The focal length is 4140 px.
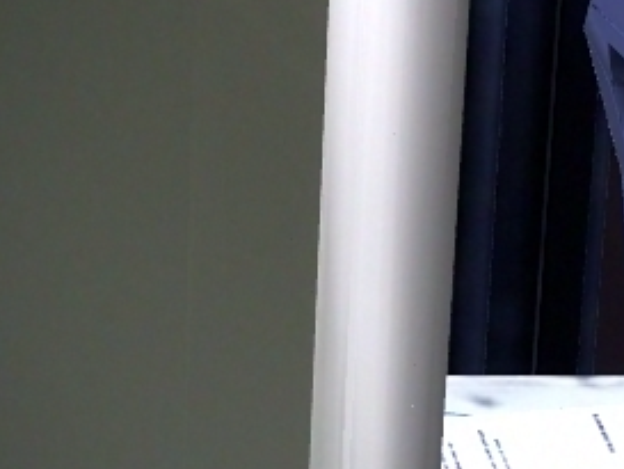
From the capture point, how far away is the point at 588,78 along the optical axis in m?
1.518

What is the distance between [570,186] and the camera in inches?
60.63

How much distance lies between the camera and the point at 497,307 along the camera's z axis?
1582 mm

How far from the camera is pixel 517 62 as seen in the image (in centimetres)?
153.0

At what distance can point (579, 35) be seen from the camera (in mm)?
1509

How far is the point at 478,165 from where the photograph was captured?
153.4 centimetres

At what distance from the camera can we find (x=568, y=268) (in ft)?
5.110
